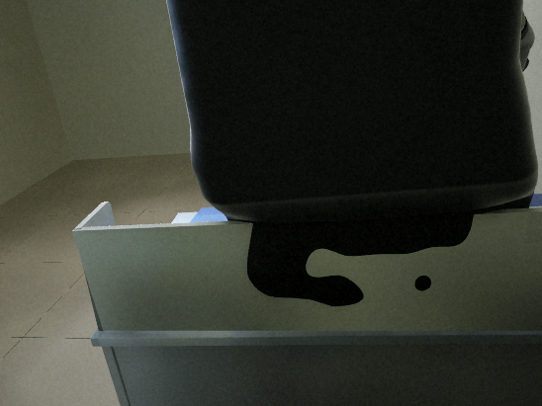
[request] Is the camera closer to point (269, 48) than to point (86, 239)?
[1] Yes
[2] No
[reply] 1
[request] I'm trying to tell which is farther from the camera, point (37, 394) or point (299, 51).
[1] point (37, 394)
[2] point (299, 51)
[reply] 1
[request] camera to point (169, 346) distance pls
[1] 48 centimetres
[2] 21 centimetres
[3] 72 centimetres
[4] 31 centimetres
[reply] 3
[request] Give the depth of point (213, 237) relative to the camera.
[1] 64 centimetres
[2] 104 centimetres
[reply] 1
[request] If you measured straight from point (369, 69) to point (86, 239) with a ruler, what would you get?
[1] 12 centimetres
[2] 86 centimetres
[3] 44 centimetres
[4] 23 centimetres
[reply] 3
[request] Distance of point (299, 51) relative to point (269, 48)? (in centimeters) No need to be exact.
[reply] 3 centimetres
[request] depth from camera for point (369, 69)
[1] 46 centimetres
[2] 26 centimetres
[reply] 1
